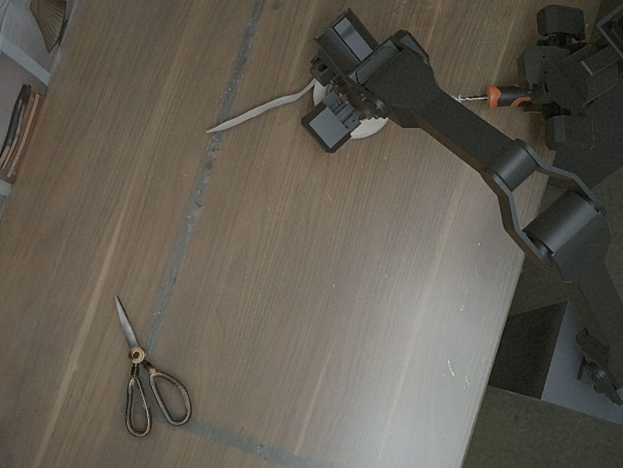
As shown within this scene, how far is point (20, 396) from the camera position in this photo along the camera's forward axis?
1.226 meters

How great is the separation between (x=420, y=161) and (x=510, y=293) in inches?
8.78

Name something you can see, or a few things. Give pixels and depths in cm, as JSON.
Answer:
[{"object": "masking tape", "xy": [319, 92], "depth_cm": 123.3}, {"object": "scissors", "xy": [138, 355], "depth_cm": 121.2}]

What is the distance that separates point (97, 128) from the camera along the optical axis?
127.3cm

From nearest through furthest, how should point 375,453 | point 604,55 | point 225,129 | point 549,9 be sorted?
1. point 604,55
2. point 549,9
3. point 375,453
4. point 225,129

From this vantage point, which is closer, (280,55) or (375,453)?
(375,453)

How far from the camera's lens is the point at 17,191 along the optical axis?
4.160 ft

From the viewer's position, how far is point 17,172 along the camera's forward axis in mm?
1273

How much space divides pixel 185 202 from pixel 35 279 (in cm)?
24.5

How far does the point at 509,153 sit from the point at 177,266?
556 mm

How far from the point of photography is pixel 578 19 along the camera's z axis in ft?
3.675

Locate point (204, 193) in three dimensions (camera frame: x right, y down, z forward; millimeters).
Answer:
(-155, -59, 1249)

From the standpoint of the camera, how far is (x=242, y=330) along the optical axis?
1218mm

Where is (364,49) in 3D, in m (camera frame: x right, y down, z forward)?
(0.062, -0.215, 1.012)

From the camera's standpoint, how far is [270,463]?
1.191 metres

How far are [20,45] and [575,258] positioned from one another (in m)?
0.765

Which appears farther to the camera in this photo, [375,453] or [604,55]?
[375,453]

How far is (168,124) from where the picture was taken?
126.7cm
